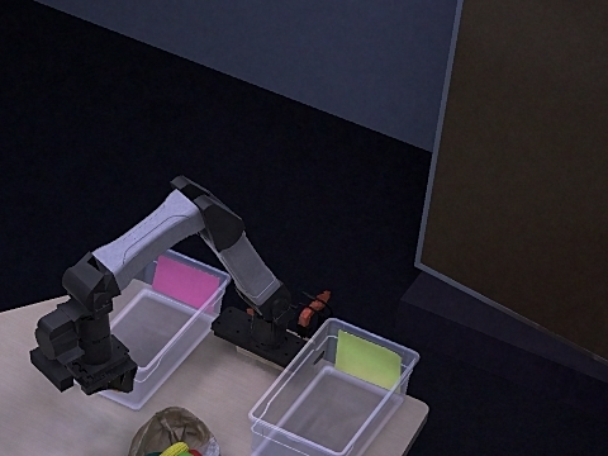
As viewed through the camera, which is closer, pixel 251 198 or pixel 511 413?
pixel 511 413

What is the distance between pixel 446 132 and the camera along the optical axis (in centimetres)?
556.4

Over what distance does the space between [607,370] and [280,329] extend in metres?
1.368

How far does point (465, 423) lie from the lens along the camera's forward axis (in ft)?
18.225

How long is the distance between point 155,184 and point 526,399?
1087 mm

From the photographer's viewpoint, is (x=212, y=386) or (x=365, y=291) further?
(x=365, y=291)

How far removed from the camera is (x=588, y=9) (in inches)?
204.65

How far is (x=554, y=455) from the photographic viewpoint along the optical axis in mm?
5508

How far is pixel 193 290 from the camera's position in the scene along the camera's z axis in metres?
4.563

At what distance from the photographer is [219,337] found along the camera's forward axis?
14.756ft

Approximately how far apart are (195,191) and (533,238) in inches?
61.97

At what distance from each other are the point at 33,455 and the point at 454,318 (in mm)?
1652

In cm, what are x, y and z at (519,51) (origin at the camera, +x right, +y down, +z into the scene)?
(45.4, -37.1, 534.1)

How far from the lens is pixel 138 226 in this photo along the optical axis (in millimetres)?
4102

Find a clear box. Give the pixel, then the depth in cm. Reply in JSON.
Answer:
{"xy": [361, 378], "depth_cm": 448.1}

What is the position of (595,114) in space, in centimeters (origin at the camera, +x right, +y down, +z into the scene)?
(61.0, -23.7, 531.8)

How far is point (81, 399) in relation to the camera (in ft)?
14.326

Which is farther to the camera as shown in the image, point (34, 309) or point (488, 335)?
point (488, 335)
